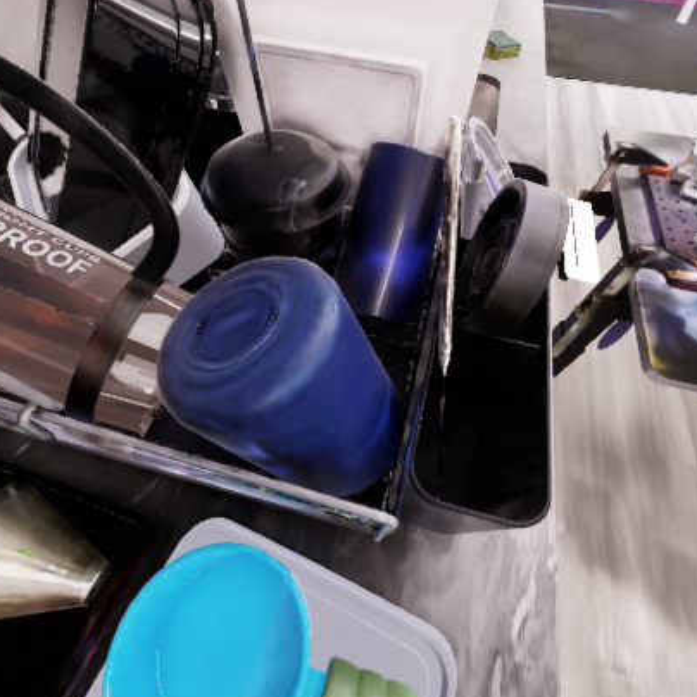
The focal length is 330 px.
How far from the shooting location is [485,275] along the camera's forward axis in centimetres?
18.9

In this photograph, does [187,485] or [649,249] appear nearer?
[187,485]

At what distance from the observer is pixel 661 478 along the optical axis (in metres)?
1.074

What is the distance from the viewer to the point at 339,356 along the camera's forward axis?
129 millimetres

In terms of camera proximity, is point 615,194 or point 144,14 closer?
point 144,14

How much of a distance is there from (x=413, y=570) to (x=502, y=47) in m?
0.975

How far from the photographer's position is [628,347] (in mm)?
1374

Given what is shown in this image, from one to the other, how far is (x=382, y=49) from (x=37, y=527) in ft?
1.250

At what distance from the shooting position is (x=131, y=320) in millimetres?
178

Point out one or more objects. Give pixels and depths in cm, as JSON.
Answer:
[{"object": "shiny metal cone", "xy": [30, 568], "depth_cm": 20.7}, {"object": "dark blue cup", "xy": [399, 251], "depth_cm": 23.1}, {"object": "french press plunger lid", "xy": [307, 190], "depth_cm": 21.8}, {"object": "blue toy saucepan", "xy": [238, 620], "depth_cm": 22.6}]

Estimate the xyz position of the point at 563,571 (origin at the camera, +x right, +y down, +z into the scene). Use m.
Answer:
(0.670, 0.705, 0.931)

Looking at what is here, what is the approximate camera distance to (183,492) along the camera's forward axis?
28.3 cm

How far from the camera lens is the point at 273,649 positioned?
216 millimetres

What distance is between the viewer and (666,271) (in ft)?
1.540

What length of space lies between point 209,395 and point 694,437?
1.731 metres

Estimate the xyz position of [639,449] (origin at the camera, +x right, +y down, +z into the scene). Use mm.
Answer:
(1072, 383, 1133)

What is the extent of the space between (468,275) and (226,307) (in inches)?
5.93

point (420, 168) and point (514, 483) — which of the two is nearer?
point (514, 483)
